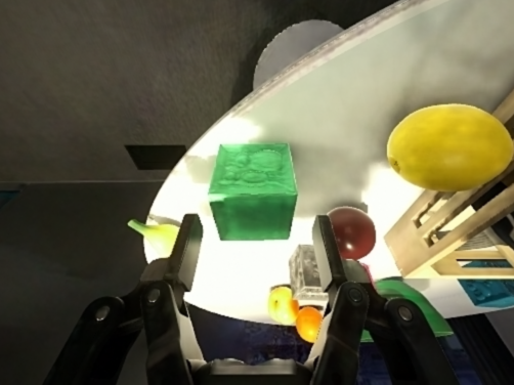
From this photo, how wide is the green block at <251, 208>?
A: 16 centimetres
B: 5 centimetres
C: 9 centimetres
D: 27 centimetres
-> B
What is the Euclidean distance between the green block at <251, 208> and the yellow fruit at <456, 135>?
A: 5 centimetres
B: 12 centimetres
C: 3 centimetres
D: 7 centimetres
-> B
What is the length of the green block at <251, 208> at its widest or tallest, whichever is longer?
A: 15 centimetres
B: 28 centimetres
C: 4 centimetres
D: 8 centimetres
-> D
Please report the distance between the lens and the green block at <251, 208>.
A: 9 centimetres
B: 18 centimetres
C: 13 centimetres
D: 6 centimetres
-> C
